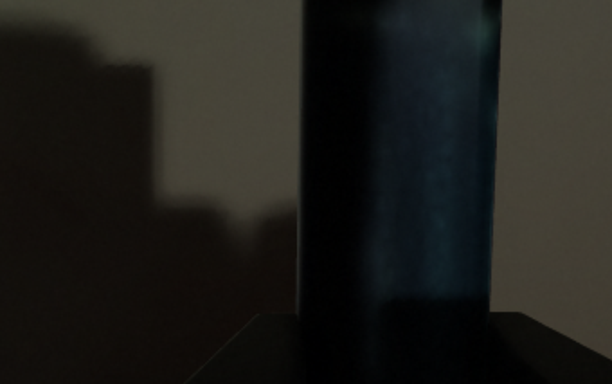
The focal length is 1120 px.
| camera depth of pixel 218,377 | 8.7 centimetres. |
| pixel 530,368 camera depth | 9.0 centimetres. |
| depth at pixel 416,150 | 9.7 centimetres. |
| pixel 423,42 camera depth | 9.5 centimetres. |
| distance between pixel 416,150 and pixel 265,372 | 2.4 centimetres. |
| camera-to-pixel 265,372 distance | 8.8 centimetres. |
| pixel 423,42 to pixel 468,301 straight line | 2.3 centimetres. |
| pixel 366,40 depth | 9.5 centimetres. |
